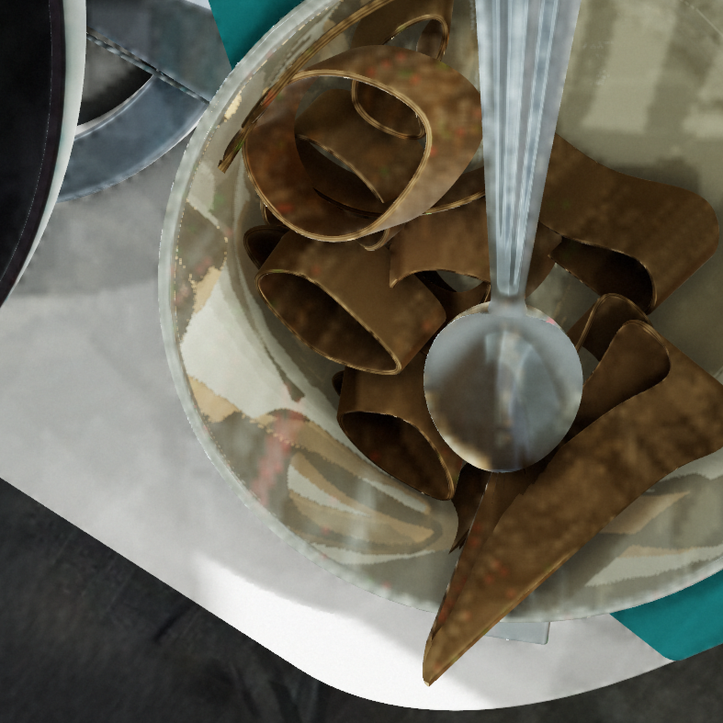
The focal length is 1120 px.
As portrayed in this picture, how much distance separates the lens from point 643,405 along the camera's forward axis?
22.7 cm

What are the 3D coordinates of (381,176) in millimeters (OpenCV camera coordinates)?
(4, -37, 224)

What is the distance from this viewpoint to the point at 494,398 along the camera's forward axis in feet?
0.750

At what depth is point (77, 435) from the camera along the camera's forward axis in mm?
305

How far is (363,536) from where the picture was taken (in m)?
0.221

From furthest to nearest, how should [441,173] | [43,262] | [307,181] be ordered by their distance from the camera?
[43,262] → [307,181] → [441,173]

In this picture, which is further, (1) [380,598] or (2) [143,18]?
(1) [380,598]

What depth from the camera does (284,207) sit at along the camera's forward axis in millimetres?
209

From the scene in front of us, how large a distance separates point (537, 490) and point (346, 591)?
10.3 centimetres

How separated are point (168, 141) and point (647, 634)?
0.149 metres

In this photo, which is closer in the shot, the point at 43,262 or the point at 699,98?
the point at 699,98

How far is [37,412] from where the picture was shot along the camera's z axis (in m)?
0.303

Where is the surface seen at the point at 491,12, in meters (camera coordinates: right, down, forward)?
(0.016, -0.042, 0.135)

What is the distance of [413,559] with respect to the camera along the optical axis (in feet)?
0.728

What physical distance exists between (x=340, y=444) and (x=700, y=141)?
99 mm

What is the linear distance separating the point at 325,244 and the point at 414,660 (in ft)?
0.496

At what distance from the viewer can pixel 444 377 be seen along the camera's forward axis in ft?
0.723
